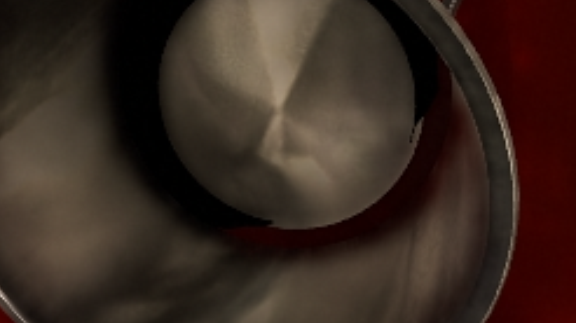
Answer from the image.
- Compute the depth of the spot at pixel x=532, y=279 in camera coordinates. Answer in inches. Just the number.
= 4.4
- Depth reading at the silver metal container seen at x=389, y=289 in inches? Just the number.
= 4.5
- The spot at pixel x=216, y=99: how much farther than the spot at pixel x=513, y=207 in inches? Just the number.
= 2.9
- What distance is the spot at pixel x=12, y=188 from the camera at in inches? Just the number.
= 4.1
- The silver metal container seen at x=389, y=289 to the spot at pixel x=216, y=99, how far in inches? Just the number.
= 2.7
